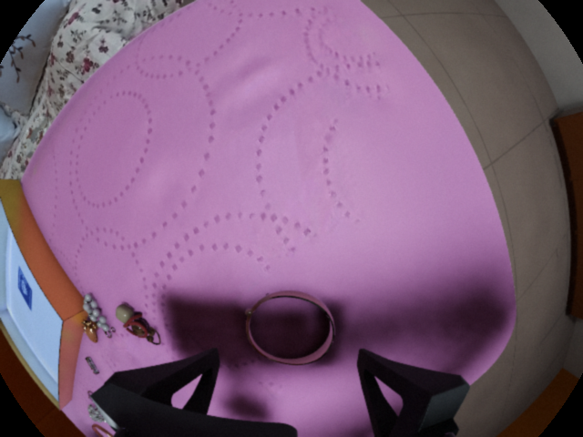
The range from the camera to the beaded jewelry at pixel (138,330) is 14.4 cm.
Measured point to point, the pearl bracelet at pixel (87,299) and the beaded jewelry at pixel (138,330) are 7.1 cm apart.
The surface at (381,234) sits 15.2 cm from the camera.
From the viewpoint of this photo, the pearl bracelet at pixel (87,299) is 14.8 cm away.
